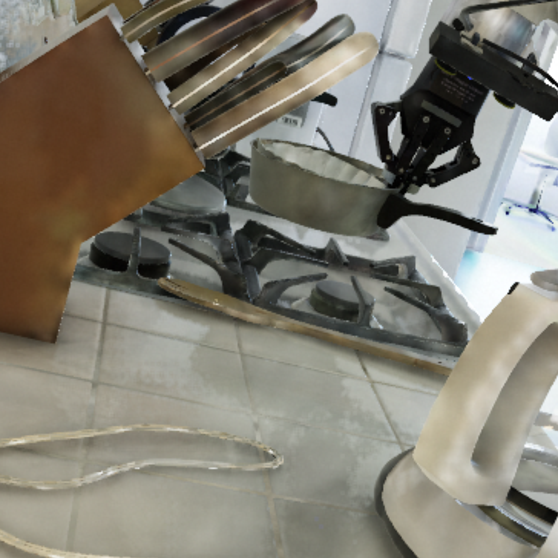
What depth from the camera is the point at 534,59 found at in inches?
40.32

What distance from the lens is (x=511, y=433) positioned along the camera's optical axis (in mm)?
497

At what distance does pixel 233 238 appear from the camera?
44.81 inches

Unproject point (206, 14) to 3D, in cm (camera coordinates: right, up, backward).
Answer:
(-11.6, 42.8, -165.1)

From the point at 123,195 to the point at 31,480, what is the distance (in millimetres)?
230

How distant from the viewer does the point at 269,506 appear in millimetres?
582

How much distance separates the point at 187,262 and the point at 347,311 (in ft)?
0.67

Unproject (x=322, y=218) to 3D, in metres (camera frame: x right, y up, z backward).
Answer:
(0.043, 0.059, -0.973)

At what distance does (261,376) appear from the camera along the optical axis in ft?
2.53

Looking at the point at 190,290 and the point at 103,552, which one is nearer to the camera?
the point at 103,552

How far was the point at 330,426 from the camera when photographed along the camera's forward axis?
2.345 ft

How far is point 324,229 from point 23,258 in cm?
36.0

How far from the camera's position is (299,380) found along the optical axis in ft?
2.57

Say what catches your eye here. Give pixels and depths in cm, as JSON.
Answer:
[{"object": "burner grate", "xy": [428, 293], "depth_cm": 108.4}, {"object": "wooden spoon", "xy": [196, 290], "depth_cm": 91.7}, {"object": "silver pot", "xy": [315, 209], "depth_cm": 97.0}, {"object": "wooden knife block", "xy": [82, 152], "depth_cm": 67.9}]

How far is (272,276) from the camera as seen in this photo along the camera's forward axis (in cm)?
116.3

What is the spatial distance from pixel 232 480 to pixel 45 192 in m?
0.24
